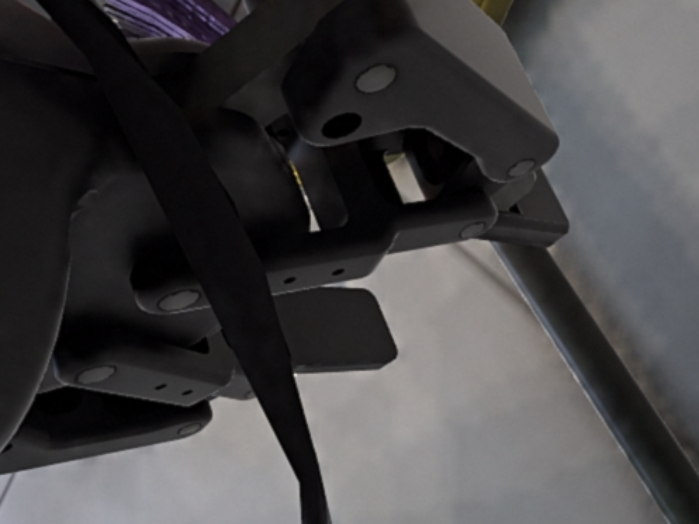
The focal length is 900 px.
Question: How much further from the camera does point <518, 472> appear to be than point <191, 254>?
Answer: 22.0 cm

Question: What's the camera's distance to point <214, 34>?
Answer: 47.9 cm

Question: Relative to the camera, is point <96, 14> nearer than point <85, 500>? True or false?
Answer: true

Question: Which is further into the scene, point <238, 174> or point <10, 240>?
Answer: point <238, 174>

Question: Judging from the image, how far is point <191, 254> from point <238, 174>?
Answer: 1.4 cm

